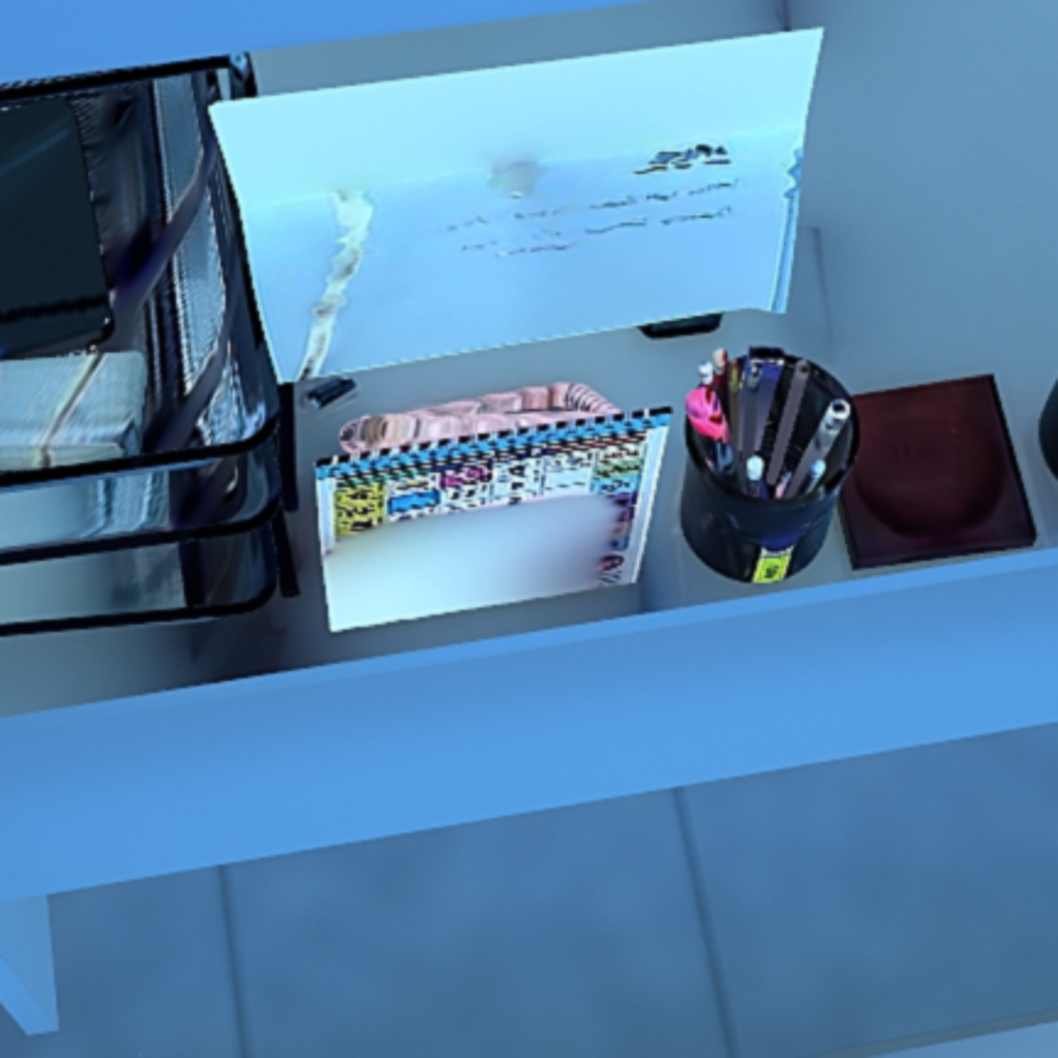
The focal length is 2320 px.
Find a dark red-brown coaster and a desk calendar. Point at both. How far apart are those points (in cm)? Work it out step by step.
Dark red-brown coaster: pixel (963, 478), depth ≈ 126.0 cm
Desk calendar: pixel (468, 549), depth ≈ 114.9 cm
Difference across the image ≈ 26.3 cm
Depth difference = 126.0 − 114.9 = 11.1 cm
Total distance = √(difference across the image² + depth difference²) = √(26.3² + 11.1²) = 28.5 cm
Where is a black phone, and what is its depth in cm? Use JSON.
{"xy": [20, 204], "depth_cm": 112.4}
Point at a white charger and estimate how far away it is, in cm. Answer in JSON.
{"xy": [11, 422], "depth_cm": 105.9}
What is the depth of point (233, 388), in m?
1.09
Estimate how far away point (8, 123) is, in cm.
114.4
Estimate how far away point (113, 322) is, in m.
1.11
